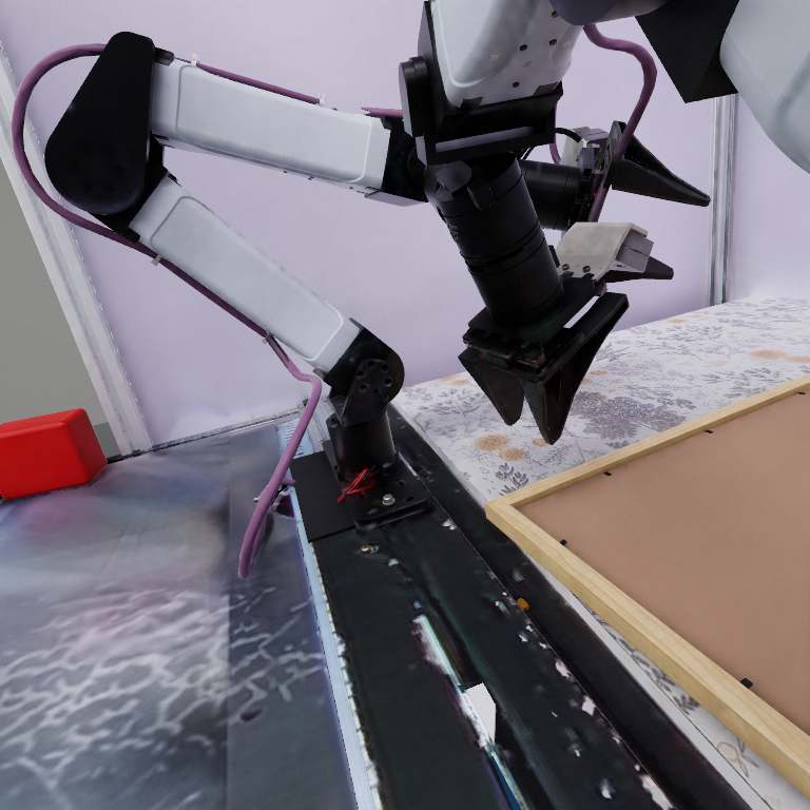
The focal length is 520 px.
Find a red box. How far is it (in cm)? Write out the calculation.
Position in the image: (56, 448)
Edge pixels: (41, 415), (56, 490)
Span in the image = sqrt((56 - 41)^2 + (490 - 415)^2) = 76 px
Real span ≈ 9.7 cm
Depth = focal length * real span / span in the image = 520 * 9.7 / 76 = 66.4 cm
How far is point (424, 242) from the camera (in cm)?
81.8
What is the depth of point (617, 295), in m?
0.387
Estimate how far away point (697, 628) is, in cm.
29.4
